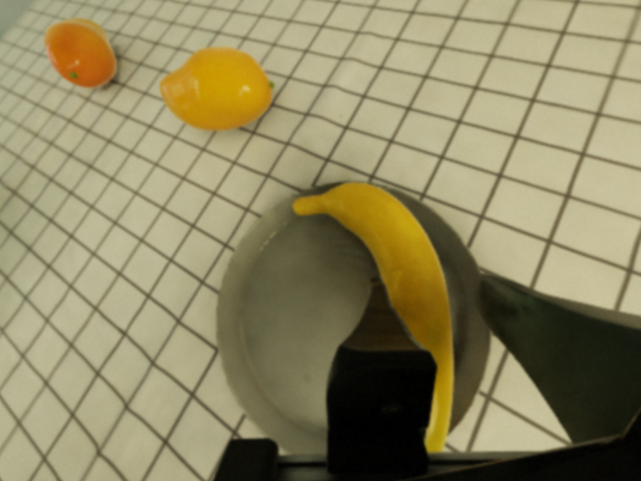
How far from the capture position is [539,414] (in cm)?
12.2

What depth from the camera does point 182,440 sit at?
0.178 meters

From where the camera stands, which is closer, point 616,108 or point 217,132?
point 616,108

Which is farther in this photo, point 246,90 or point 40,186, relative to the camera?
point 40,186

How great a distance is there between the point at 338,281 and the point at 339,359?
0.121 metres

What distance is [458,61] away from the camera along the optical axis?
206 millimetres

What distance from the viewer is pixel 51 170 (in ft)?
1.054

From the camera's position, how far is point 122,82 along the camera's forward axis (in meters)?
0.336

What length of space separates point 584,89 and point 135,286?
17.48 inches

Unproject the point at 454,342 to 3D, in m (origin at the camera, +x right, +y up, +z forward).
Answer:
(0.091, -0.068, 0.136)

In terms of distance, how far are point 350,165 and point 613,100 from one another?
0.710 feet

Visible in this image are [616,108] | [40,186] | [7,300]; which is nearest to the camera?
[616,108]

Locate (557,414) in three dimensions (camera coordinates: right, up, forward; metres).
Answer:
(0.084, -0.061, 0.068)

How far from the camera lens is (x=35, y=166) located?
1.086 feet

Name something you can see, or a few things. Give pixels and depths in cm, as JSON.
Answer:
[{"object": "yellow orange mango", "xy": [229, 80], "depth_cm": 20.2}]

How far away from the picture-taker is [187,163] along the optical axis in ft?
0.855

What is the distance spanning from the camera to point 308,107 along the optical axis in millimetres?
237

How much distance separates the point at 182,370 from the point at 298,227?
0.520 ft
